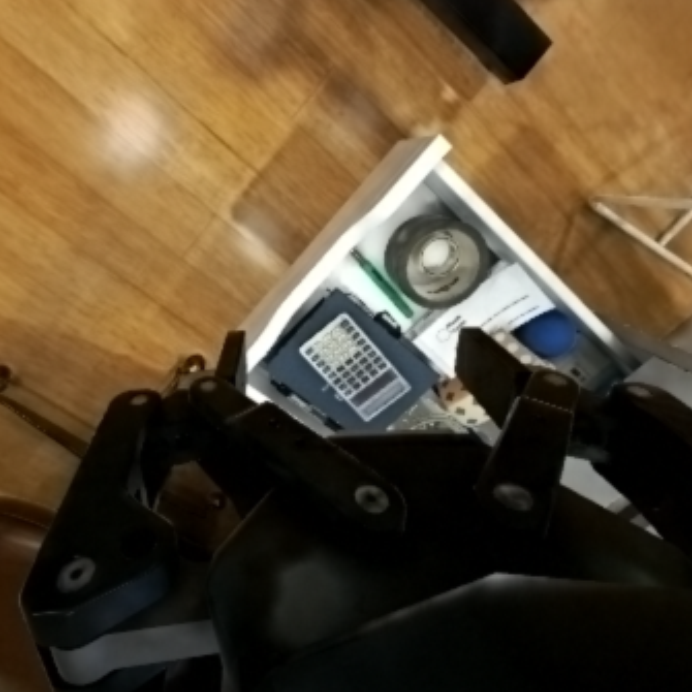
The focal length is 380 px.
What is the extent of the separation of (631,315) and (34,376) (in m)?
1.639

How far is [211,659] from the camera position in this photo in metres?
1.085

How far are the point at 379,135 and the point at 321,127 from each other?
0.441 ft

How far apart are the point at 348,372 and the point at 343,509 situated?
0.396 meters

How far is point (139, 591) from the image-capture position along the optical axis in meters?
0.062

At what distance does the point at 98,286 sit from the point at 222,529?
2.888 feet

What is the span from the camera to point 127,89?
664 mm

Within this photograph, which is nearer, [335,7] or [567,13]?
[335,7]

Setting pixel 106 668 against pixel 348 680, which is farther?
pixel 106 668

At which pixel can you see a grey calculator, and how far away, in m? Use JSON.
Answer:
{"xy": [366, 385], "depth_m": 0.483}

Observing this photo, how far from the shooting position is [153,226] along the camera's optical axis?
0.804m

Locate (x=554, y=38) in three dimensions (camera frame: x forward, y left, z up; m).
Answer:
(0.843, -0.421, 0.680)

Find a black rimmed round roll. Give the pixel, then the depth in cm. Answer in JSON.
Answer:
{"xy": [472, 265], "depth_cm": 44.7}

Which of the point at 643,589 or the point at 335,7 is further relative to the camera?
the point at 335,7

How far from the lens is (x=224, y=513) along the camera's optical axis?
1.253m

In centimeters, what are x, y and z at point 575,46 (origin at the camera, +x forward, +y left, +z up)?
(86.2, -46.8, 66.9)

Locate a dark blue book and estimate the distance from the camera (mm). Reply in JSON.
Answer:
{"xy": [300, 379], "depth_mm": 469}

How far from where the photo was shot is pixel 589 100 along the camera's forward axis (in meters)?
0.925

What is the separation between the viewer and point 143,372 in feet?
3.178

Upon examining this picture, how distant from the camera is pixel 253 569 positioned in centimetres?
6.7
